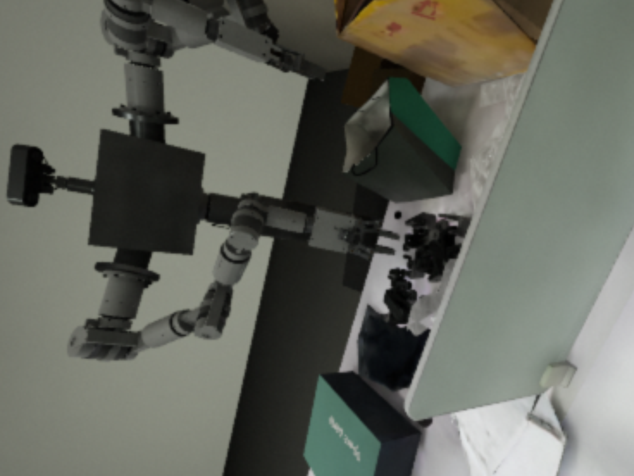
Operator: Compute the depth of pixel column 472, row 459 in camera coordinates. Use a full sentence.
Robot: Pixel column 472, row 459 sits 559 mm from the camera.
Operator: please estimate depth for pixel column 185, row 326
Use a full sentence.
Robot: Pixel column 185, row 326 has a depth from the camera of 989 mm.
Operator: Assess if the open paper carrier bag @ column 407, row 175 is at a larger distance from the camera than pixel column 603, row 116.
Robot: Yep
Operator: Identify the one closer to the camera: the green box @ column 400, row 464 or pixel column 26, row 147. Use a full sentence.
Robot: Comparing the green box @ column 400, row 464 and pixel column 26, row 147, the smaller distance from the camera belongs to the green box @ column 400, row 464.
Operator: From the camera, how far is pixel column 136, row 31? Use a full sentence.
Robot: The scene depth at pixel column 136, row 31 is 714 mm.
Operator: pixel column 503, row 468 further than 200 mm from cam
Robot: Yep
